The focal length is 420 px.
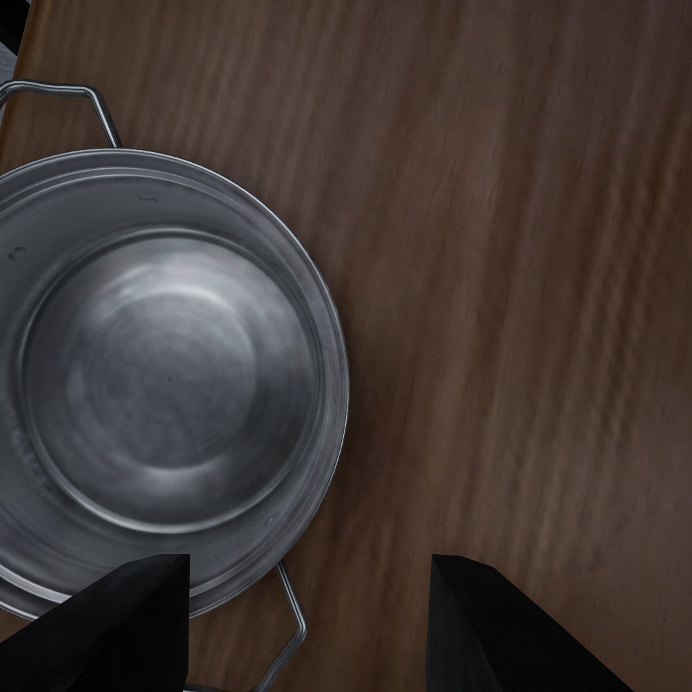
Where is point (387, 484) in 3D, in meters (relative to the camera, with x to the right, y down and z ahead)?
(0.012, 0.038, 0.116)

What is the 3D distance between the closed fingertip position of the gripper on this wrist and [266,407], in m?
0.052

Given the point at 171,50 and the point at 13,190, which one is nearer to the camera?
the point at 13,190

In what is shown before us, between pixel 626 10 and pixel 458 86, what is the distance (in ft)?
0.167

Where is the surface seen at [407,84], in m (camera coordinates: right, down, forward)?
(0.017, -0.074, 0.118)

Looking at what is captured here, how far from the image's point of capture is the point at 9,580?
8.9 centimetres

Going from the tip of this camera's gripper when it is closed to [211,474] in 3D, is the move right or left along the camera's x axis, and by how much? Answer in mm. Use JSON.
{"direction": "left", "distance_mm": 30}

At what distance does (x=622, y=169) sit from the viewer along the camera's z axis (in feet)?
0.382

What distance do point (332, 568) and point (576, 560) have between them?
67 mm

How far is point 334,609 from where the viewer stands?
0.380 ft

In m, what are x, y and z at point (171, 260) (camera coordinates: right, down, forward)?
(-0.048, -0.024, 0.117)

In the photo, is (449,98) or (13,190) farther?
(449,98)

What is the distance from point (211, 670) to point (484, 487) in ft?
0.299

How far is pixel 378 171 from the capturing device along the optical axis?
0.387ft

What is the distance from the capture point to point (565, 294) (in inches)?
4.57

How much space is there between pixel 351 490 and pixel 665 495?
0.280 ft

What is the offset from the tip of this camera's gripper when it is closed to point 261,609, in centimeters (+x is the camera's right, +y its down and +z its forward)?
(-1.7, 2.6, 4.1)

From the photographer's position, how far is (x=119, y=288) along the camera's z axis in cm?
11.7

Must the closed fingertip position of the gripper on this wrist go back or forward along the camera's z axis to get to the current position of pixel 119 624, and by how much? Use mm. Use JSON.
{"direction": "back", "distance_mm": 23}

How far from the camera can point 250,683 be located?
11.6cm

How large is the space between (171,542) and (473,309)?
0.103 m

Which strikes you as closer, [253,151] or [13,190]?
[13,190]

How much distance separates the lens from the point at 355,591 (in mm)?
116

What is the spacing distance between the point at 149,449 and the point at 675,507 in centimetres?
14.4

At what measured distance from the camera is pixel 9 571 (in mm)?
90
